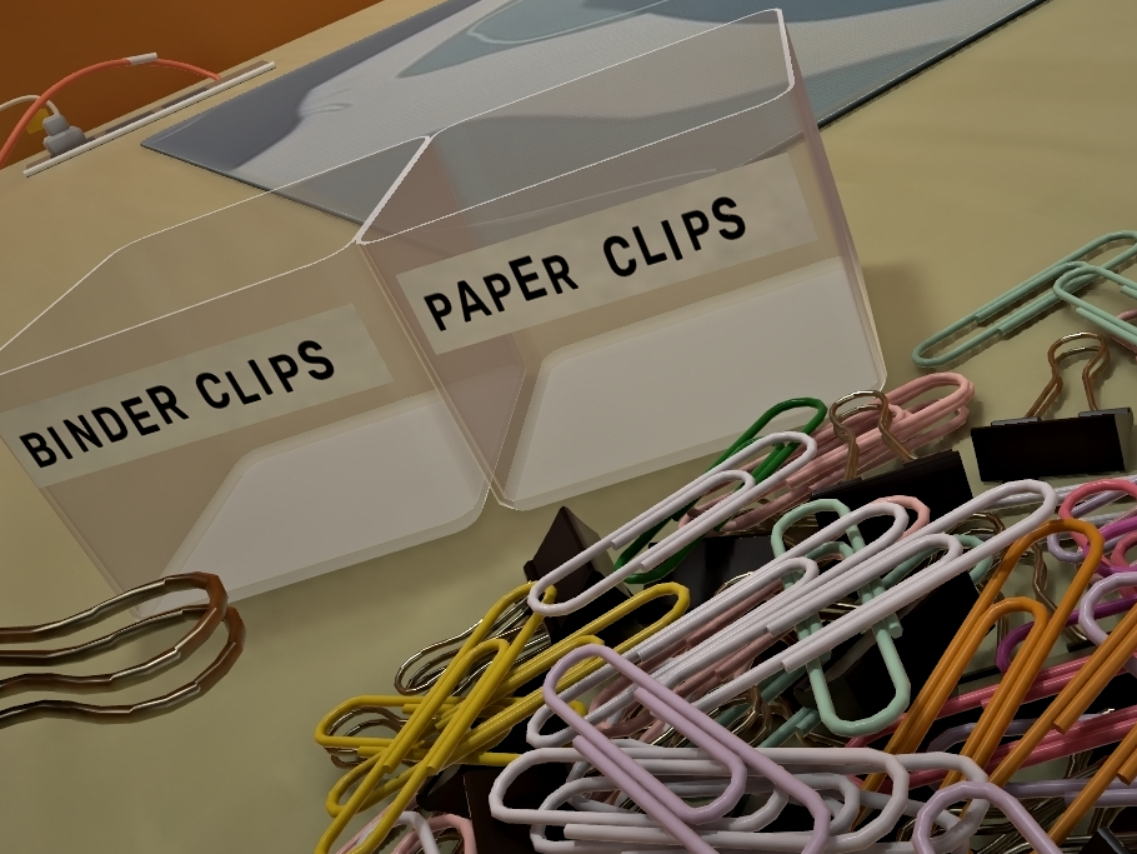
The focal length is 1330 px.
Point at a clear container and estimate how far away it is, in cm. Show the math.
Location: (401, 389)
Endpoints: (38, 491), (839, 197)
Size in pixels = √((839 − 38)² + (491 − 197)²) = 853 px
Physical size ≈ 14.4 cm
Distance = focal length × physical size / size in pixels = 1330 × 14.4 / 853 = 22.5 cm
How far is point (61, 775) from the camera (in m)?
0.21
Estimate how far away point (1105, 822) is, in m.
0.13
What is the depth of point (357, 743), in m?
0.17
